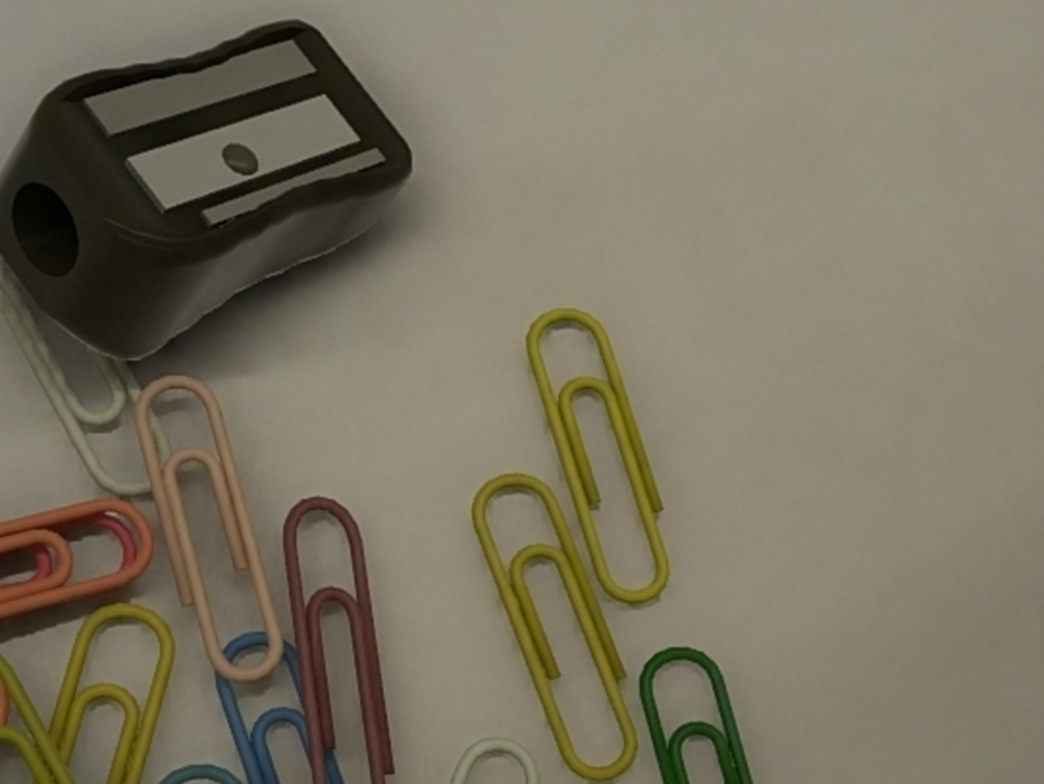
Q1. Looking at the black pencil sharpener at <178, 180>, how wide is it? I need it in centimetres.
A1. 2.3 centimeters

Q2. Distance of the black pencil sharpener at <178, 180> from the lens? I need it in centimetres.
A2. 16.7 centimeters

